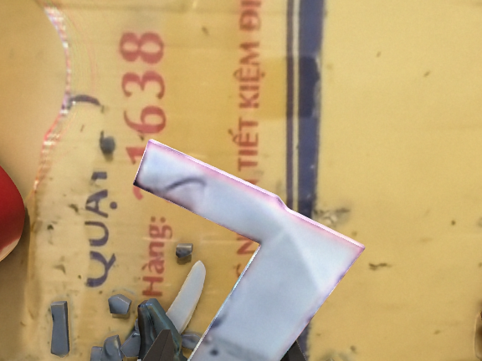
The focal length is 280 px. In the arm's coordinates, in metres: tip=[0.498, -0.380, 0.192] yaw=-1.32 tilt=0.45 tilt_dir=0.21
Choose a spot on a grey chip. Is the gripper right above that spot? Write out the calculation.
Grey chip: at (62, 323)
Spot straight below the gripper: (228, 243)
Gap right in the picture ~ -0.137 m
Gap up in the picture ~ -0.066 m
Picture right, in the arm's axes = (cos(yaw), sin(yaw)) = (cos(-1.32), sin(-1.32)) = (0.248, -0.969)
Picture up, in the arm's axes = (-sin(yaw), cos(yaw)) = (0.969, 0.248)
Move = gap right * picture right + gap up * picture up = -0.137 * (0.248, -0.969) + (-0.066) * (0.969, 0.248) = (-0.098, 0.116) m
New position = tip + move = (0.498, -0.380) + (-0.098, 0.116) = (0.400, -0.264) m
Distance to move = sqrt((-0.098)**2 + 0.116**2) = 0.152 m
Lined up (within 0.02 m)? 0.152 >= 0.02, so no
